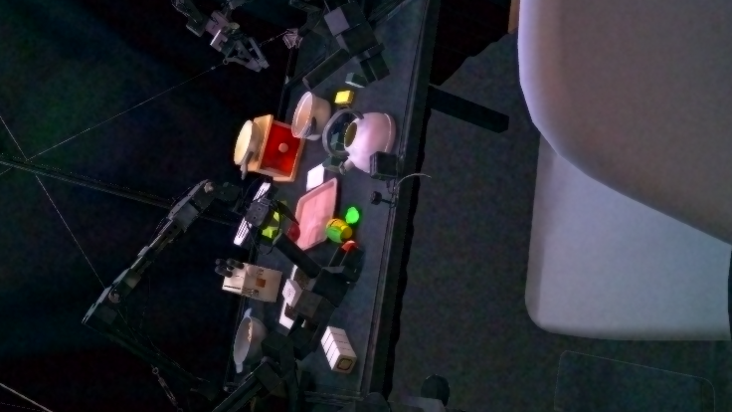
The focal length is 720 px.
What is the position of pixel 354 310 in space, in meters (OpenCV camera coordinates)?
(-0.023, 0.201, 1.387)

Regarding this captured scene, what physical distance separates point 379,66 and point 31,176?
1.075 metres

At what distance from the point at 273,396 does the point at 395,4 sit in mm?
874

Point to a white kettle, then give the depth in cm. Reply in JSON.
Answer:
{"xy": [368, 136], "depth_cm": 141.6}

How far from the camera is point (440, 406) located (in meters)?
1.023

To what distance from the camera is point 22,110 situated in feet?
5.831

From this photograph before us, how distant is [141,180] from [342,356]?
0.872m

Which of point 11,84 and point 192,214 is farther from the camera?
point 11,84

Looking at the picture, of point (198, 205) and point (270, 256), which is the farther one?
point (270, 256)

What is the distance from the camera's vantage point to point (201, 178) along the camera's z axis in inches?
77.71

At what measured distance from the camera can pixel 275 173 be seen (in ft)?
6.164

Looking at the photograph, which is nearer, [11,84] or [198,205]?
[198,205]

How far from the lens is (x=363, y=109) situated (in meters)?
1.609

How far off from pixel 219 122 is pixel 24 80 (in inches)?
20.53

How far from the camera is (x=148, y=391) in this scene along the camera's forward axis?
1808mm

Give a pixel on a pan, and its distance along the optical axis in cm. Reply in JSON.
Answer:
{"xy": [243, 151], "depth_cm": 193.6}

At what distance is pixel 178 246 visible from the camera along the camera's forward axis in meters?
1.910

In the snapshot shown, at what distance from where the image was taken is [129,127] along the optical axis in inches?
74.89

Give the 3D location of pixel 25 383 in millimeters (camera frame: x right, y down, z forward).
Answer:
(-814, 425, 1674)

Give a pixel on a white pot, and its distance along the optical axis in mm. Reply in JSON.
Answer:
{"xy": [311, 128], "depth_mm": 1735}
